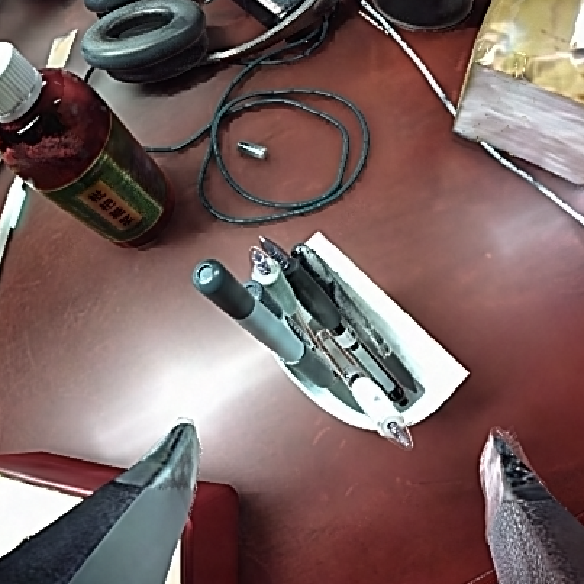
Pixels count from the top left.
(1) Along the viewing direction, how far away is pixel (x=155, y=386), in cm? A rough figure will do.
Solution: Around 31 centimeters.
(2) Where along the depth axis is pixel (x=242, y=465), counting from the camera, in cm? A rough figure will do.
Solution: Roughly 29 centimeters.
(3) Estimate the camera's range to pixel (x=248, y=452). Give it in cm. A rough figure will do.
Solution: It's about 29 centimeters away.
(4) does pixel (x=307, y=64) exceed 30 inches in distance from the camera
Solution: No
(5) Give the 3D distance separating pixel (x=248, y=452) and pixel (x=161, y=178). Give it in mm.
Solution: Estimated: 179 millimeters.
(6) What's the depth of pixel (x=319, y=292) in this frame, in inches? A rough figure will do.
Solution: 8 inches from the camera.
